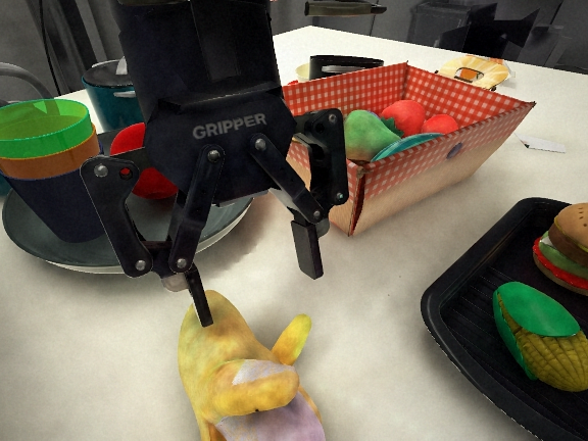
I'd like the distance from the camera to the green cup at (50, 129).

The camera is 0.282 meters from the green cup at (50, 129).

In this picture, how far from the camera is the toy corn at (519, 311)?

Approximately 0.233 meters.

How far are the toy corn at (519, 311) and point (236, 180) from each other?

Roughly 0.214 meters.

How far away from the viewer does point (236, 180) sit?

0.172 meters, roughly.

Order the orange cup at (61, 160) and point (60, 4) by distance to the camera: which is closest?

The orange cup at (61, 160), I think.

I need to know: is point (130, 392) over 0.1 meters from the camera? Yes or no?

yes

